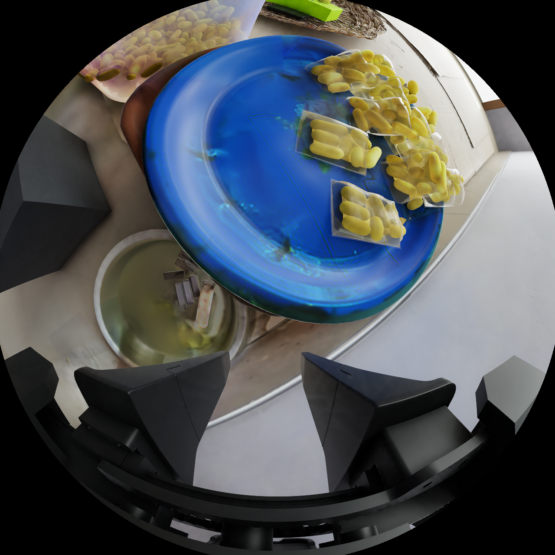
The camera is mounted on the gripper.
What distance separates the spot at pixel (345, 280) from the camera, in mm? About 173 mm from the camera.
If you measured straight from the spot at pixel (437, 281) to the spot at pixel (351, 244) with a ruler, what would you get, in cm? Straight line: 14.0 cm.
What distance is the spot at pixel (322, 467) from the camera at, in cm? Maybe 9.5 cm.
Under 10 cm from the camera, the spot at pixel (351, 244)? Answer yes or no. No
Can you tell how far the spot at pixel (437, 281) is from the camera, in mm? Maybe 195 mm.
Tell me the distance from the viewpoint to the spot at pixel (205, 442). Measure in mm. Somewhere near 153 mm.
